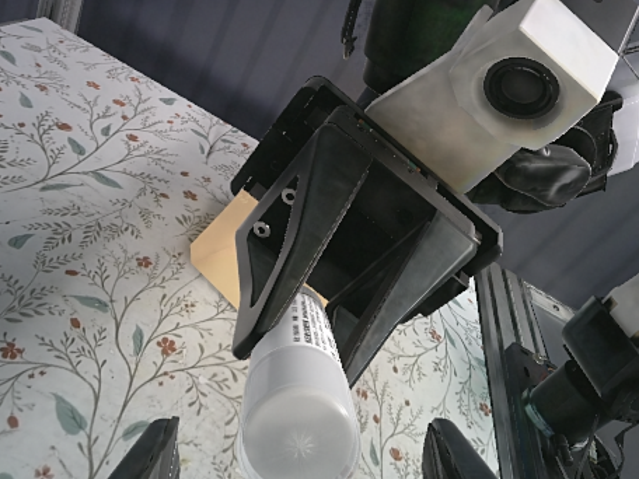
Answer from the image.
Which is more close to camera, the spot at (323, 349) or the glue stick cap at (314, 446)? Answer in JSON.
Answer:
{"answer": "glue stick cap at (314, 446)"}
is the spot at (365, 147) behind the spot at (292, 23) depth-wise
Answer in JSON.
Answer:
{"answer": false}
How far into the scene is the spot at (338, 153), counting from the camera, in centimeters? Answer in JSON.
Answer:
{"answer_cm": 17.5}
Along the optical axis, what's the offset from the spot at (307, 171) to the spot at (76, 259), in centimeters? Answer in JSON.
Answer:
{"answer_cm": 24.7}
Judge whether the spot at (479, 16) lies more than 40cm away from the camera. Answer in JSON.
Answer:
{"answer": false}
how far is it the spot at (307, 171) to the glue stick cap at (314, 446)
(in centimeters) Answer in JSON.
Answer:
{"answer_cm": 9.3}
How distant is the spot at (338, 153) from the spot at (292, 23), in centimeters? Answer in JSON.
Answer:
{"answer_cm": 58.8}
